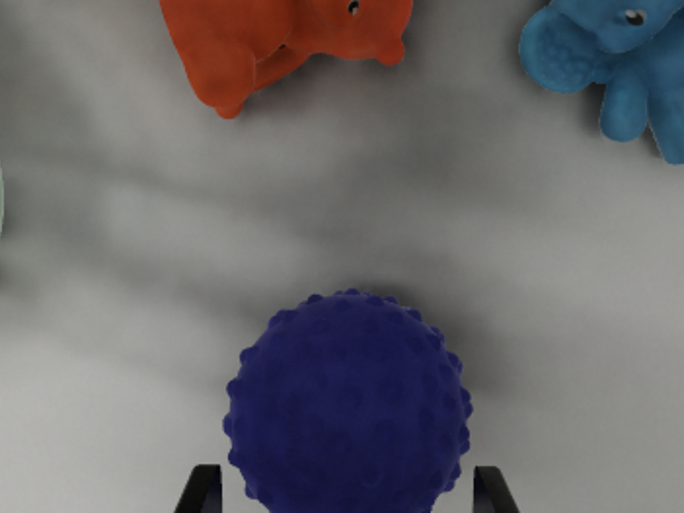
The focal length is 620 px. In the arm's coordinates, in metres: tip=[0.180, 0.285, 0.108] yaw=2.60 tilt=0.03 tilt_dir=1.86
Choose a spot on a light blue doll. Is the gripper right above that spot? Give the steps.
Light blue doll: pixel (649, 36)
Spot straight below the gripper: (339, 364)
Error right in the picture ~ 0.105 m
Error up in the picture ~ 0.128 m
Picture right, in the arm's axes = (cos(yaw), sin(yaw)) = (cos(2.60), sin(2.60)) = (-0.857, 0.516)
Picture up, in the arm's axes = (-sin(yaw), cos(yaw)) = (-0.516, -0.857)
Move = error right * picture right + error up * picture up = 0.105 * (-0.857, 0.516) + 0.128 * (-0.516, -0.857) = (-0.156, -0.056) m
Target = tip + move = (0.180, 0.285) + (-0.156, -0.056) = (0.024, 0.229) m
Distance to move = sqrt((-0.156)**2 + (-0.056)**2) = 0.166 m
Lined up (within 0.02 m)? 0.166 >= 0.02, so no
